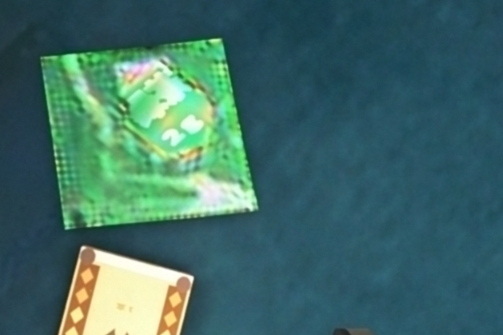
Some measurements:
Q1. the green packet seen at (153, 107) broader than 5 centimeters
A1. yes

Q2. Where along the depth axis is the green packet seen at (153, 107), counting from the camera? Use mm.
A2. 330

